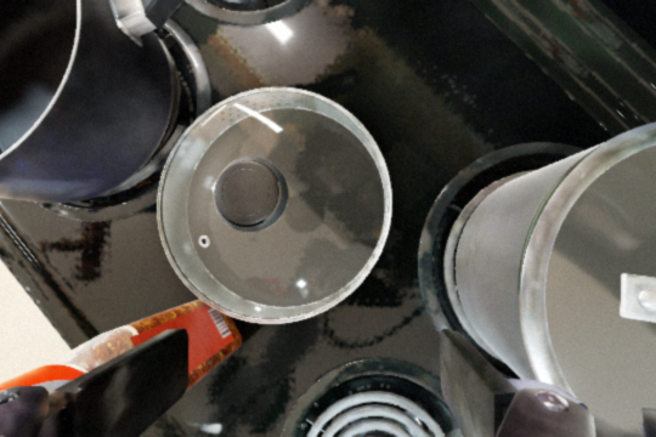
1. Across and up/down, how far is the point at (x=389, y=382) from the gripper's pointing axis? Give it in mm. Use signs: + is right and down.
[47, 114]
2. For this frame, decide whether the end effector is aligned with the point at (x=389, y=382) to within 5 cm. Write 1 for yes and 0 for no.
0
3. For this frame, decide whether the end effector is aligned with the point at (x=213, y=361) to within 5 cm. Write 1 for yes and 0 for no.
0
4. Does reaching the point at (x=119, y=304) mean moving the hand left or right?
left
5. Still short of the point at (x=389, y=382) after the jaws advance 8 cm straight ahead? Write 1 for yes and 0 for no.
1
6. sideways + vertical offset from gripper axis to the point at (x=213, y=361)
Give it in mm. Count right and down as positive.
[-97, 57]
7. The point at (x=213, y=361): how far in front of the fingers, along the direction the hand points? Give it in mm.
104
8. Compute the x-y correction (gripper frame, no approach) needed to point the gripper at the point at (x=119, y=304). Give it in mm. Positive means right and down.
[-221, 28]
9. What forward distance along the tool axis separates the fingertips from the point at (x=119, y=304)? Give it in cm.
16.0
